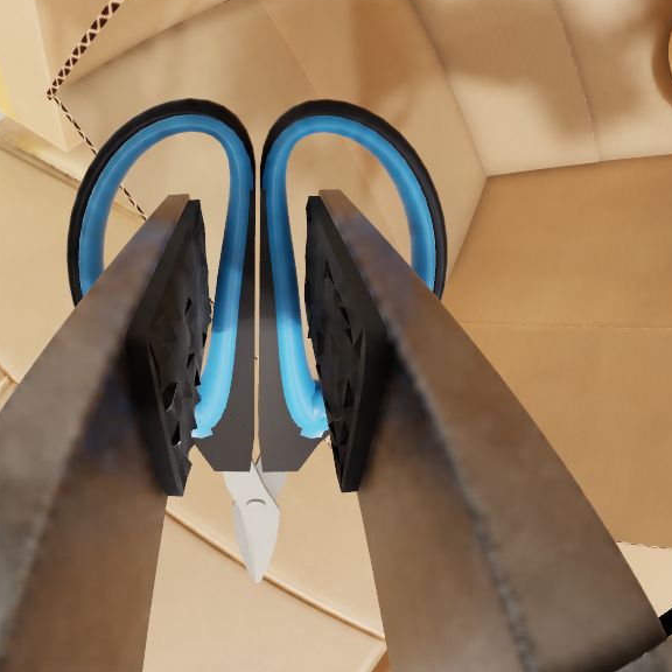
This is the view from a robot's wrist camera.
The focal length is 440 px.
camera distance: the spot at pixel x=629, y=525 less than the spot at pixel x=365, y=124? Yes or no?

No.

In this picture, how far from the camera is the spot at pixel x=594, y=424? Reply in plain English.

About 195 millimeters from the camera.

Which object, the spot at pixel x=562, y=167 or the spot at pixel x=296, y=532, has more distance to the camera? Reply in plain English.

Probably the spot at pixel x=562, y=167.

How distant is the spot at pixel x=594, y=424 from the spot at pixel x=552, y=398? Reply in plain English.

Around 29 millimeters.

